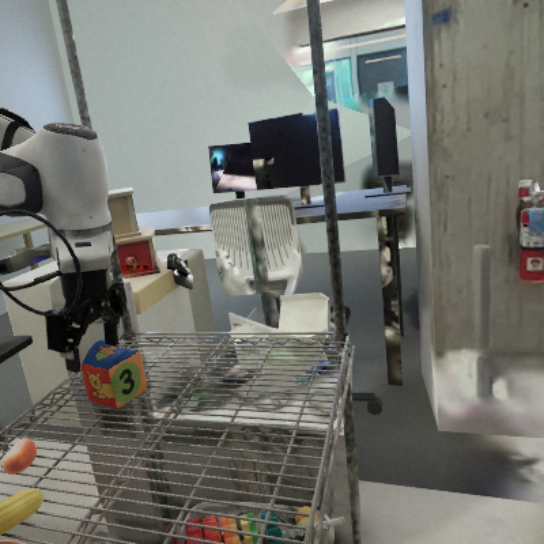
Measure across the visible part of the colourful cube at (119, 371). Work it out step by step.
Physical span ~ 10.7 cm
Edges: (84, 379), (144, 366)
Span in pixels = sqrt((144 - 84)**2 + (379 - 366)**2) = 61 px
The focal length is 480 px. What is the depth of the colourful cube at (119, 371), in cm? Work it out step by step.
Distance = focal length * physical span / span in pixels = 480 * 10.7 / 61 = 84.2 cm
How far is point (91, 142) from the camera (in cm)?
62.3
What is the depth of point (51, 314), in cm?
63.8
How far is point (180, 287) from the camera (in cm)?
147.1
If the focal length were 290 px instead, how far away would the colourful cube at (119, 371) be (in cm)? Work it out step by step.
Distance = focal length * physical span / span in pixels = 290 * 10.7 / 61 = 50.9 cm
